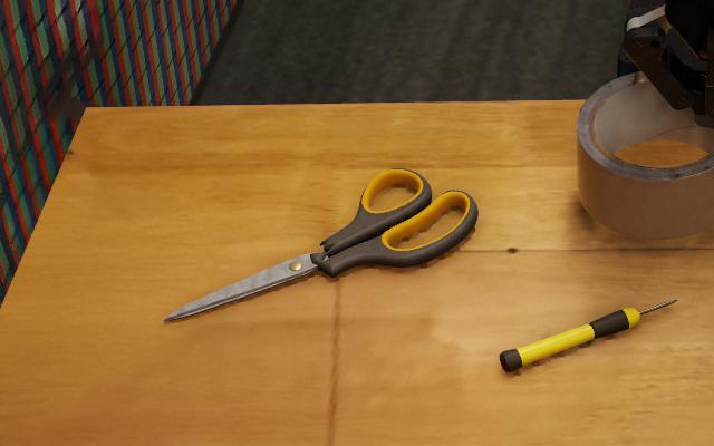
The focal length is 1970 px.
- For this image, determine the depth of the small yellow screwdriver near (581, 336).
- 1092mm
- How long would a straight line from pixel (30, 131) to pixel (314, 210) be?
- 851mm
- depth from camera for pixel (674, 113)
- 1177mm
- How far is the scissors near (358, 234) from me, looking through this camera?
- 1167mm
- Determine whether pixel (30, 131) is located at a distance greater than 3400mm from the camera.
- no
